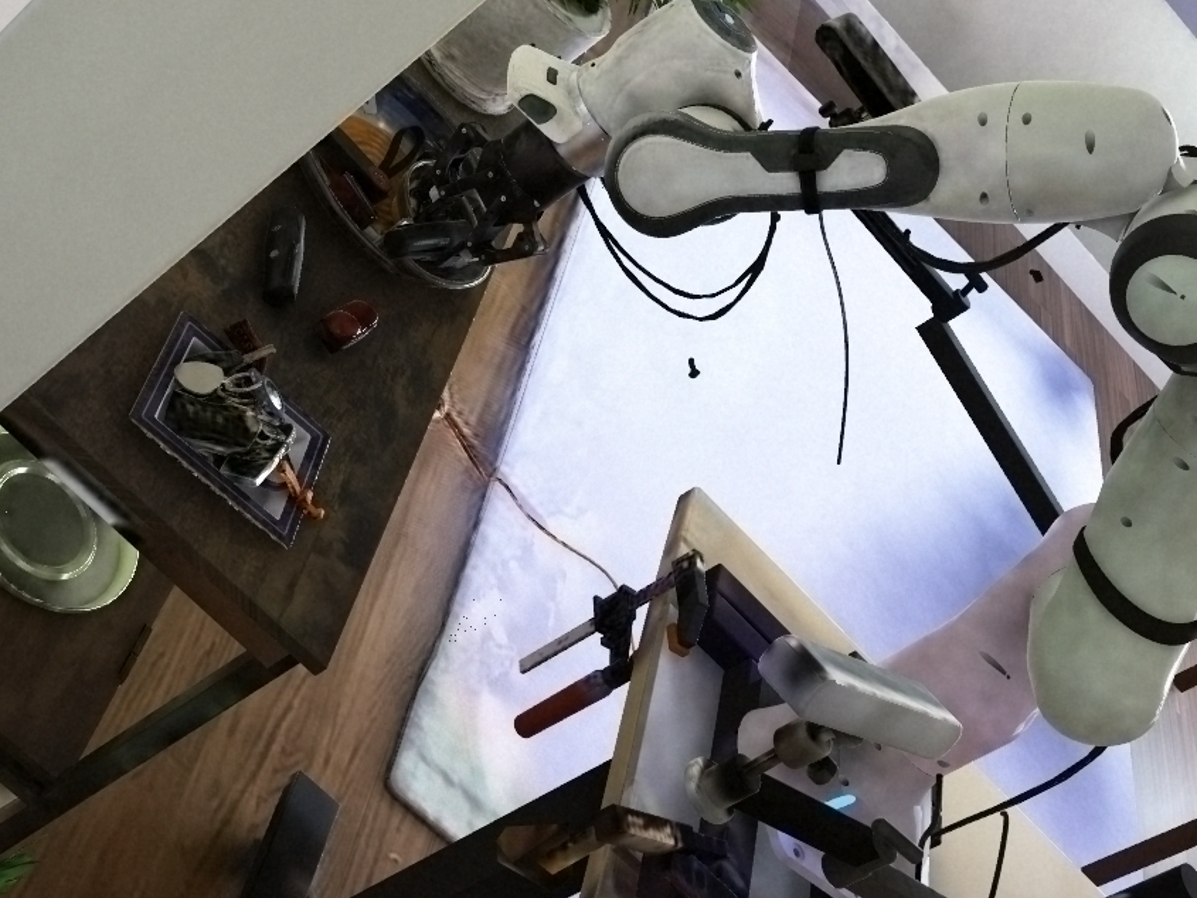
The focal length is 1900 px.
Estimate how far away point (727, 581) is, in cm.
188.5
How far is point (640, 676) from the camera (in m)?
1.79
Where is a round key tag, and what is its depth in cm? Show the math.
Location: (186, 374)
Edges: (176, 365), (281, 398)
Size in the image = √((281 - 176)² + (398 - 365)²) = 110 px
Real size ≈ 8.9 cm
Distance from the camera = focal length × real size / size in the image = 1900 × 8.9 / 110 = 153.7 cm
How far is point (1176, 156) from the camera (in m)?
1.40
